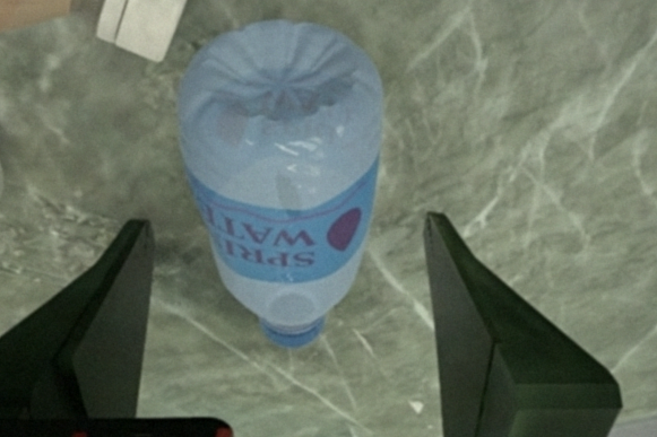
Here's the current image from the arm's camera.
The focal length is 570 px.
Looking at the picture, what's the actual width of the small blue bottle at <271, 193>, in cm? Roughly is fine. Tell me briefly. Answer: 6cm or so.
